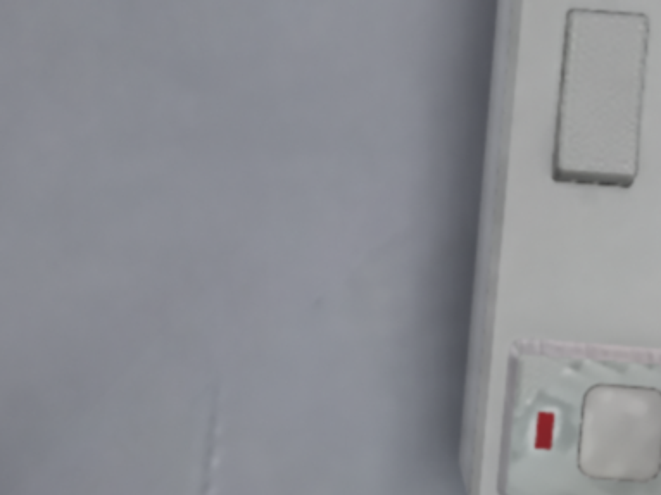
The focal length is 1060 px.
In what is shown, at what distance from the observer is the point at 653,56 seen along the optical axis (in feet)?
0.583

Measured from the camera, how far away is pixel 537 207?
0.182m

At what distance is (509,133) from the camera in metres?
0.181

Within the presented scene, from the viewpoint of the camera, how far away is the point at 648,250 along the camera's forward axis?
0.181 m

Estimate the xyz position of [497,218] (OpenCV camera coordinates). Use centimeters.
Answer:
(2.9, -0.5, 18.4)

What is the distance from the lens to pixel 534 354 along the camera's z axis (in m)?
0.183

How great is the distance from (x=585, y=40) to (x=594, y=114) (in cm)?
1.3

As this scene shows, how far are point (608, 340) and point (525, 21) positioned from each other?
0.188ft

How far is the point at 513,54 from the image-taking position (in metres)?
0.180

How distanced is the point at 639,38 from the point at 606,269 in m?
0.040

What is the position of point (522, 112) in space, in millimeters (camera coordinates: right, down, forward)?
(33, -23, 180)

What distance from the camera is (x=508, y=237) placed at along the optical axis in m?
0.183

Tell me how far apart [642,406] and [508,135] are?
0.053 meters

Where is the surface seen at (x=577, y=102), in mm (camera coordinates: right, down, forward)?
(42, -25, 179)

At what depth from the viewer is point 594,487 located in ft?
0.604

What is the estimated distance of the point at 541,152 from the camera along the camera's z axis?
0.181 meters

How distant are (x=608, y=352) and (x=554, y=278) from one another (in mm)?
16
